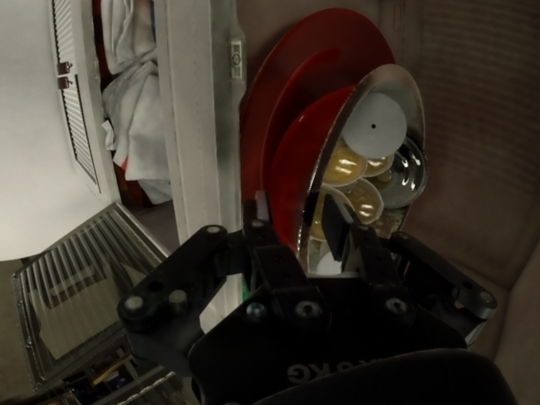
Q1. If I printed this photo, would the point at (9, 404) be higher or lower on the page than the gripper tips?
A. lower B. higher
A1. A

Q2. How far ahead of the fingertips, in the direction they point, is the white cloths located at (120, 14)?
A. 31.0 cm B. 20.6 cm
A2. B

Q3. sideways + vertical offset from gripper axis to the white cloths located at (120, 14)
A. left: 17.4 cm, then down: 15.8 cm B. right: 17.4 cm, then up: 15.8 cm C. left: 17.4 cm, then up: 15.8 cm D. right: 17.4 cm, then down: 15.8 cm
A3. C

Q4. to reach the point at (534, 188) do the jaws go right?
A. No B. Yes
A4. B

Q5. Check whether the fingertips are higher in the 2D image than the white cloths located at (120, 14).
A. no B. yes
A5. A

